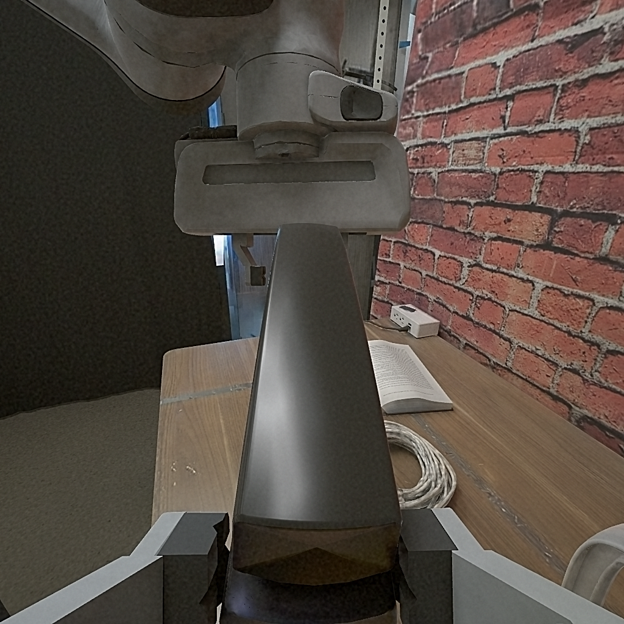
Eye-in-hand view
Prompt: Which is farther out, the coiled cable at [436, 482] or the point at [266, 141]?
Response: The coiled cable at [436, 482] lies farther out.

Prompt: Which is farther out, the black stapler at [301, 506] or the point at [434, 27]?
Response: The point at [434, 27] lies farther out.

Prompt: Which is farther out, the white power outlet box at [423, 322] or the point at [404, 402]?
Response: The white power outlet box at [423, 322] lies farther out.

Prompt: Which is farther out, the point at [600, 261] or the point at [479, 3]?
Response: The point at [479, 3] lies farther out.

